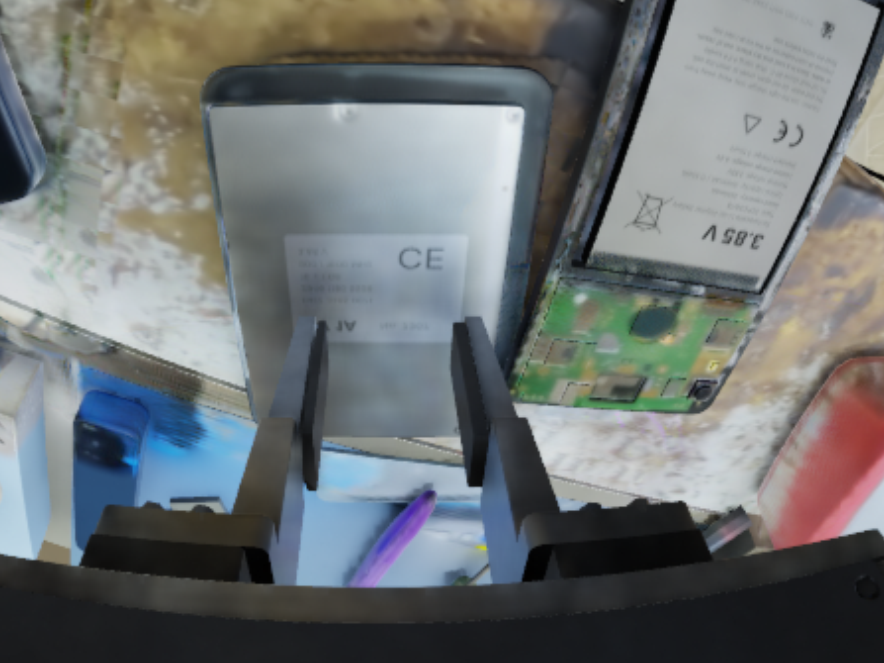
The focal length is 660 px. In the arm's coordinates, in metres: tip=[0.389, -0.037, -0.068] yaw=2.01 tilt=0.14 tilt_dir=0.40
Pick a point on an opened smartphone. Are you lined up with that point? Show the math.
Opened smartphone: at (590, 357)
Going straight down, the gripper lands at: (389, 308)
Gap right in the picture ≈ 0.057 m
Gap up in the picture ≈ -0.013 m
Picture right, in the arm's axes = (cos(yaw), sin(yaw)) = (cos(2.01), sin(2.01)) = (-0.425, 0.905)
Picture up, in the arm's axes = (-sin(yaw), cos(yaw)) = (-0.905, -0.425)
Move = gap right * picture right + gap up * picture up = 0.057 * (-0.425, 0.905) + (-0.013) * (-0.905, -0.425) = (-0.012, 0.057) m
New position = tip + move = (0.389, -0.037) + (-0.012, 0.057) = (0.377, 0.020) m
Distance to move = sqrt((-0.012)^2 + 0.057^2) = 0.058 m
Lined up (within 0.02 m)? 0.058 >= 0.02, so no
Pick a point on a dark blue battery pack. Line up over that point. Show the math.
Dark blue battery pack: at (113, 450)
Going straight down, the gripper lands at: (389, 308)
Gap right in the picture ≈ -0.089 m
Gap up in the picture ≈ -0.053 m
Picture right, in the arm's axes = (cos(yaw), sin(yaw)) = (cos(2.01), sin(2.01)) = (-0.425, 0.905)
Picture up, in the arm's axes = (-sin(yaw), cos(yaw)) = (-0.905, -0.425)
Move = gap right * picture right + gap up * picture up = -0.089 * (-0.425, 0.905) + (-0.053) * (-0.905, -0.425) = (0.086, -0.058) m
New position = tip + move = (0.389, -0.037) + (0.086, -0.058) = (0.475, -0.095) m
Distance to move = sqrt(0.086^2 + (-0.058)^2) = 0.104 m
Lined up before moving (within 0.02 m)? 0.104 >= 0.02, so no
